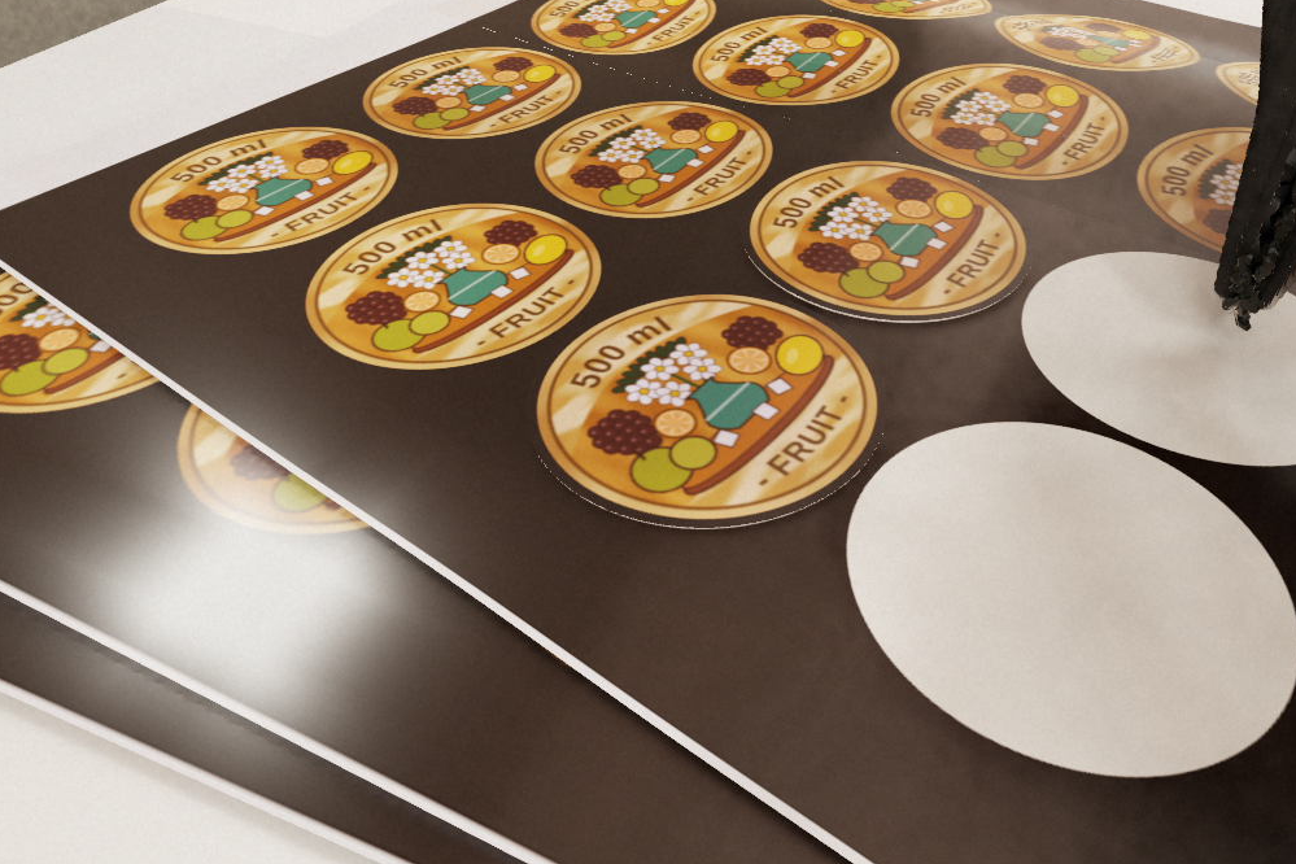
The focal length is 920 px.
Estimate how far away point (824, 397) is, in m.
0.162
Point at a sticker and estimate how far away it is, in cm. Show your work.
Position in the image: (697, 437)
Edges: (525, 408), (887, 408)
Size in the image = 887 - 525 = 362 px
True size ≈ 6.3 cm
Distance = focal length * true size / size in the image = 920 * 6.3 / 362 = 16.0 cm
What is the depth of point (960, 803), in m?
0.110
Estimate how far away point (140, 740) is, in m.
0.120
